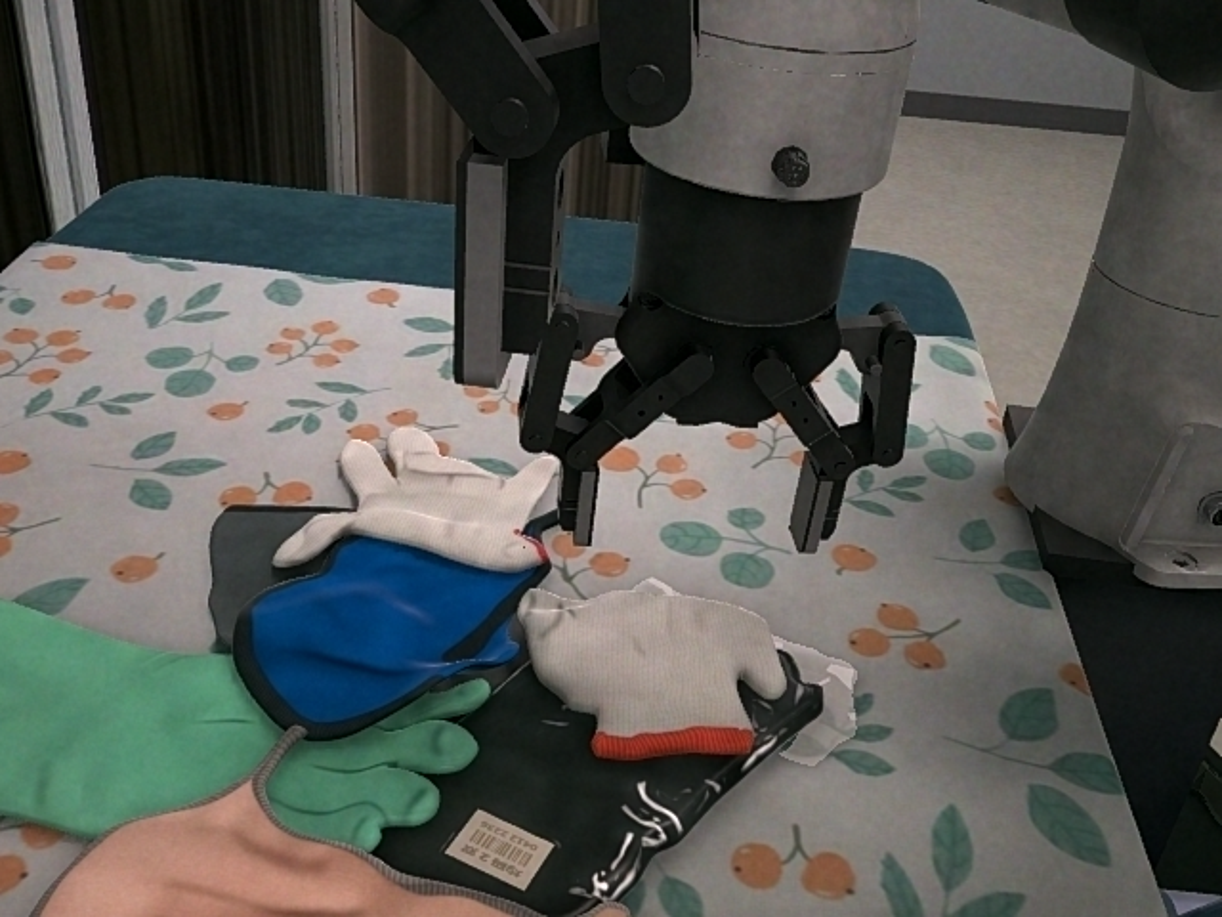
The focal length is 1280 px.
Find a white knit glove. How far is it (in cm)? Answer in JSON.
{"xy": [629, 660], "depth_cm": 57.7}
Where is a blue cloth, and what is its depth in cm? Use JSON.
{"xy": [407, 606], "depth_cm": 62.1}
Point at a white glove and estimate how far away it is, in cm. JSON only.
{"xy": [409, 505], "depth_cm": 69.5}
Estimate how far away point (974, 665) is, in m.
0.63
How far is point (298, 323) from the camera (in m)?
0.89
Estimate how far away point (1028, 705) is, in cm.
60.6
